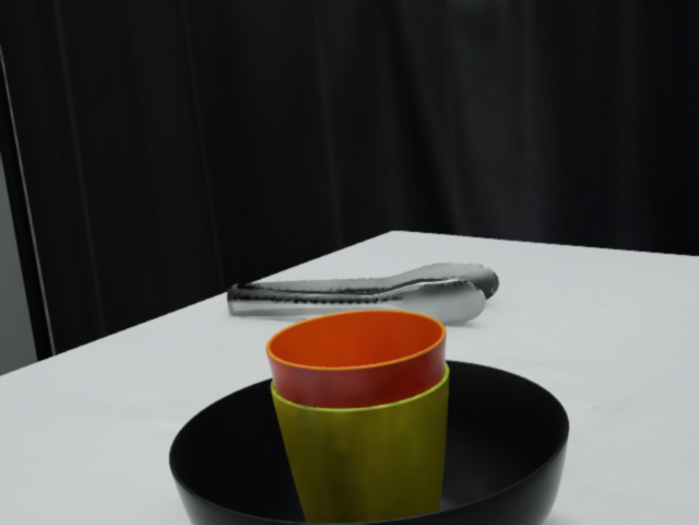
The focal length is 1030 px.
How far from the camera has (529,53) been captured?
120.5 cm

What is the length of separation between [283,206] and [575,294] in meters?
0.784

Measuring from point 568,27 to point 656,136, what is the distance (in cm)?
15.9

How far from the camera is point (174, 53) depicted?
1665mm

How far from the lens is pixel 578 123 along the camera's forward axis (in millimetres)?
1199

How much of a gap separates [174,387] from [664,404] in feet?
1.074

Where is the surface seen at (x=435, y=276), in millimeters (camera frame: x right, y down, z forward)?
(70, 11, 840)

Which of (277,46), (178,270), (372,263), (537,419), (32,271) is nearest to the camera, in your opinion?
(537,419)

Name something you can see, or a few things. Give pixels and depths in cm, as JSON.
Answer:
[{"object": "orange cup", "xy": [410, 347], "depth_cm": 46.3}]

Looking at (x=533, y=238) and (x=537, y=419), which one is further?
(x=533, y=238)

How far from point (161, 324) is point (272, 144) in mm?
709

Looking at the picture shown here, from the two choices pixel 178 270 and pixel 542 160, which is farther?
pixel 178 270

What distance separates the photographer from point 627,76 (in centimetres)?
116.2

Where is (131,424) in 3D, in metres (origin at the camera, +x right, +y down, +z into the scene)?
(-0.139, 0.104, 0.658)

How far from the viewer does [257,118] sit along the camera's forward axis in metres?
1.535

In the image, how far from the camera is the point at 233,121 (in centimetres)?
158.1

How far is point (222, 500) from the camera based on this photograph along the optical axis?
0.474 metres

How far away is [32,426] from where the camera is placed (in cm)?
67.2
